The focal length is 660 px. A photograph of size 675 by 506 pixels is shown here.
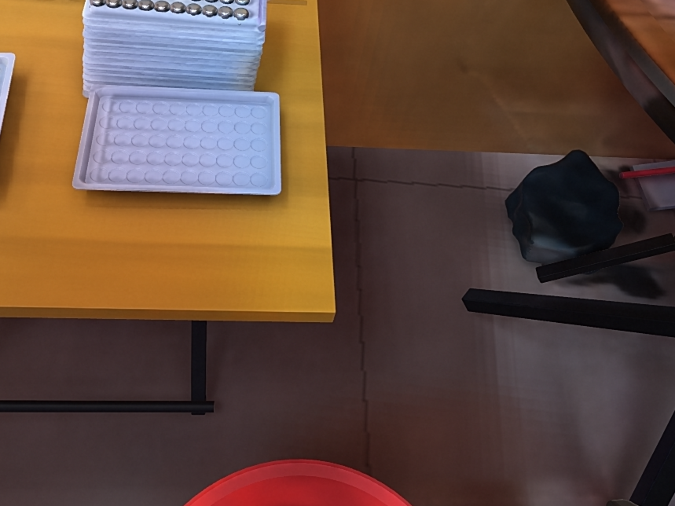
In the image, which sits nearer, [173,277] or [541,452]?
[173,277]

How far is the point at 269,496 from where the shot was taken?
56.3 centimetres

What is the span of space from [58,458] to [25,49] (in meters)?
0.569

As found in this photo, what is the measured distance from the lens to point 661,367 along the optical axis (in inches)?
42.13

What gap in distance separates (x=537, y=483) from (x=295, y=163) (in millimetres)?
667

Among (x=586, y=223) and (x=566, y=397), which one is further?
(x=586, y=223)

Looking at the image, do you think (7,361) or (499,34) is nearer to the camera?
(7,361)

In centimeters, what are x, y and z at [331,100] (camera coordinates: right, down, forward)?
(-1.0, -26.2, 111.9)

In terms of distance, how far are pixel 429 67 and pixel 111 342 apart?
66.0 cm

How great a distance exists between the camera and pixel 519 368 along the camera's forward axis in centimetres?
103.5

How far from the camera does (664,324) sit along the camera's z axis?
823mm

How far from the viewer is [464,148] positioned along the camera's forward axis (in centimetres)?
125.2

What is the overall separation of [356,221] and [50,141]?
0.696 m

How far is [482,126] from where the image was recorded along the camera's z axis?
1200mm

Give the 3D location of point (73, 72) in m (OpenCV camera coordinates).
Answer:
(-0.216, -0.148, 0.528)

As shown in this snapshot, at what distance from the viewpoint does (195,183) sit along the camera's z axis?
1.535ft

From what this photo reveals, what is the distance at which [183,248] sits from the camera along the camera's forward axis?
456mm

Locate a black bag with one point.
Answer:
(543, 218)

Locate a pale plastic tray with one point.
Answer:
(145, 144)
